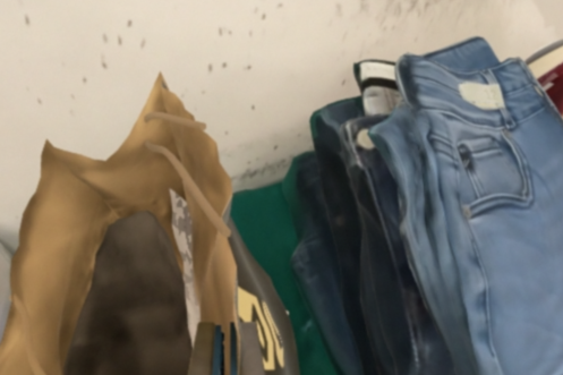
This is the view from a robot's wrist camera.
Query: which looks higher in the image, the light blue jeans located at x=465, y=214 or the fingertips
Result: The light blue jeans located at x=465, y=214.
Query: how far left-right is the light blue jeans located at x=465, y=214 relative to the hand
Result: 142 mm to the right.
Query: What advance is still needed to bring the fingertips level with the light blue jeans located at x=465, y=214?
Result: 73 mm.
